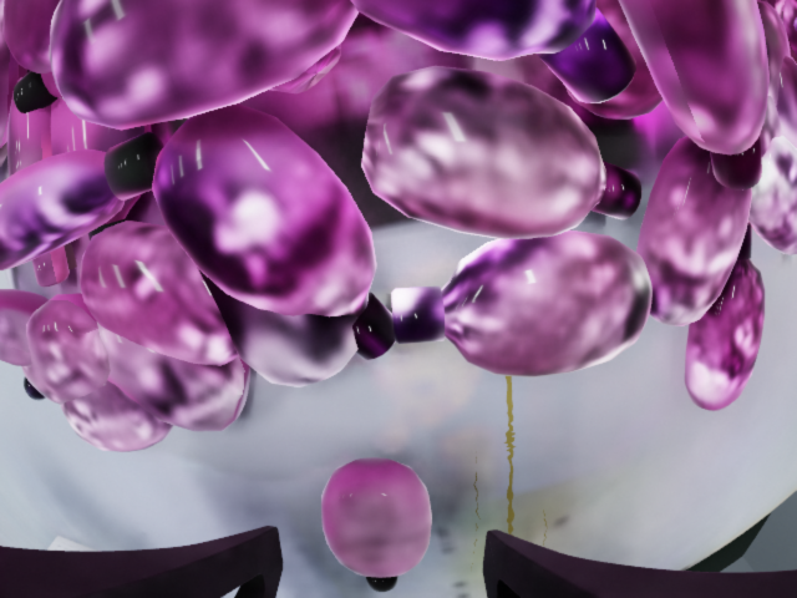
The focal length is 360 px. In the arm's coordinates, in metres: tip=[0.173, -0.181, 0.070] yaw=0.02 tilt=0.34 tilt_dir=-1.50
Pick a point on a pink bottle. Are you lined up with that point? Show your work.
Pink bottle: pixel (370, 492)
Where the gripper would land: (383, 487)
Gap right in the image ≈ -0.004 m
Gap up in the image ≈ -0.001 m
Image right, in the arm's axes = (cos(yaw), sin(yaw)) = (cos(0.02), sin(0.02)) = (1.000, 0.020)
Image up, in the arm's axes = (-sin(yaw), cos(yaw)) = (-0.020, 1.000)
Move = gap right × image right + gap up × image up = -0.004 × (1.000, 0.020) + (-0.001) × (-0.020, 1.000) = (-0.004, -0.001) m
Goal = tip + move = (0.173, -0.181) + (-0.004, -0.001) = (0.169, -0.182) m
Distance to move = √((-0.004)² + (-0.001)²) = 0.004 m
Lined up (within 0.02 m)? 0.004 < 0.02, so yes
